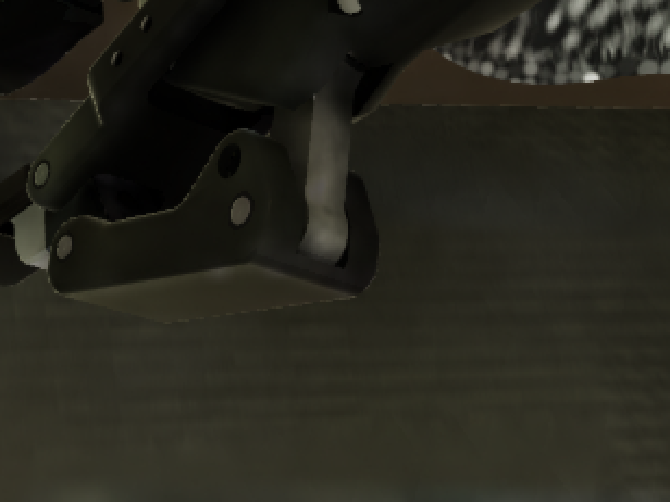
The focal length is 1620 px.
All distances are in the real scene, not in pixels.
Between pixel (107, 27) and pixel (540, 279), the distance is 0.612 m.
The camera is separated from pixel (107, 27) by 0.626 m.
The scene depth at pixel (568, 392) is 1.119 m.
